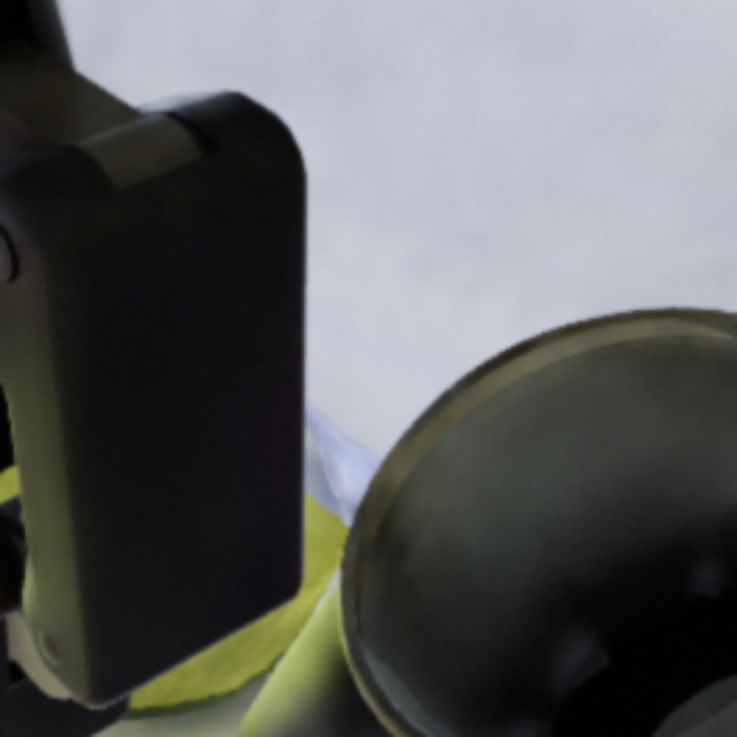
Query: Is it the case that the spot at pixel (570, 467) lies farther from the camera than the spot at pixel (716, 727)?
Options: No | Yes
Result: Yes
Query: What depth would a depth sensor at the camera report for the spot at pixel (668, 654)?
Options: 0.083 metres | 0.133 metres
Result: 0.133 metres
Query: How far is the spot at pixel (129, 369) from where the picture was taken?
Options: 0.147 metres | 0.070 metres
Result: 0.147 metres
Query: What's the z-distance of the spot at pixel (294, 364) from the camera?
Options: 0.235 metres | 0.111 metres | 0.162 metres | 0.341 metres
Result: 0.162 metres
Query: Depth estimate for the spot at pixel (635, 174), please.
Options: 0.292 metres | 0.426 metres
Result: 0.426 metres
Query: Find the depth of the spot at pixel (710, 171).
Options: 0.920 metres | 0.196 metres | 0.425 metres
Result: 0.425 metres
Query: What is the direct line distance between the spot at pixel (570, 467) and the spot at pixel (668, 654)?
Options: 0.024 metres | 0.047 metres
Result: 0.024 metres
